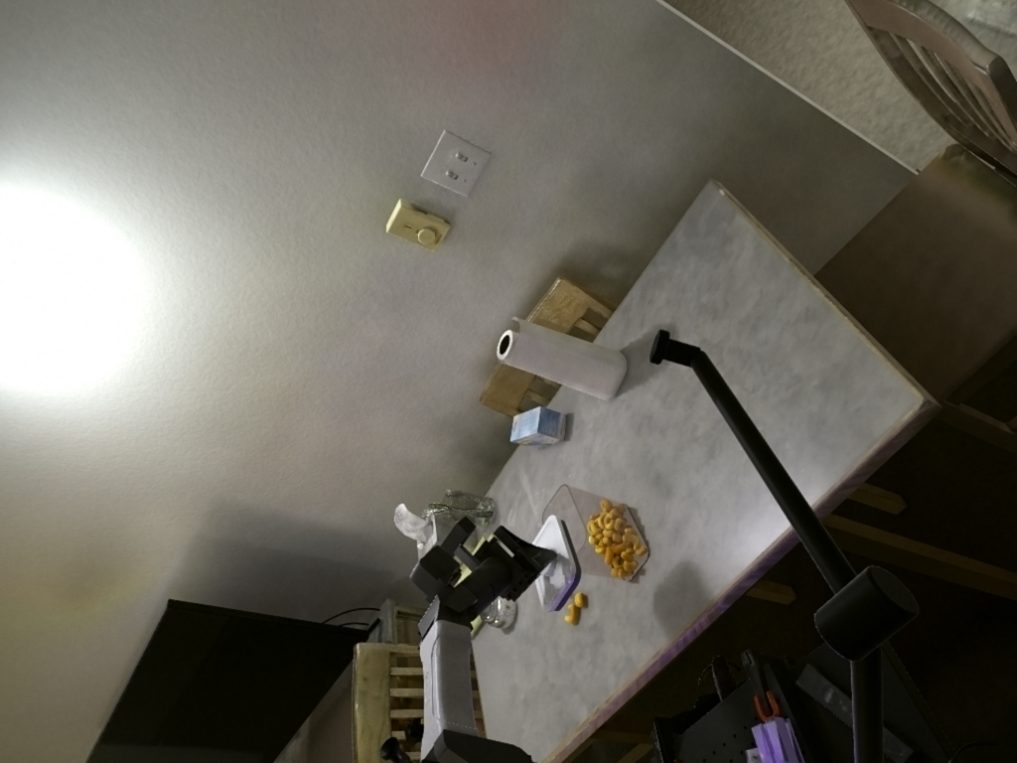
- Could you tell me how far apart the white paper towel roll @ (x=540, y=342) and the light blue tea box @ (x=540, y=420) really are?
1) 0.28 metres 2) 0.54 metres 3) 0.14 metres 4) 0.07 metres
- 1
- will need to grip the white paper towel roll @ (x=540, y=342), how wide is it
1) 0.02 metres 2) 0.10 metres 3) 0.04 metres 4) 0.06 metres
- 2
- How far does the white paper towel roll @ (x=540, y=342) lie from the point of view of this shot?
1) 0.44 metres 2) 1.52 metres 3) 0.82 metres
- 2
- How much does the white paper towel roll @ (x=540, y=342) measure along its longest side?
1) 0.29 metres 2) 0.44 metres 3) 0.67 metres 4) 0.19 metres
- 1
- Which one is closer to the lens, the white lid @ (x=554, y=595) or the light blue tea box @ (x=540, y=420), in this image?
1) the light blue tea box 2) the white lid
- 2
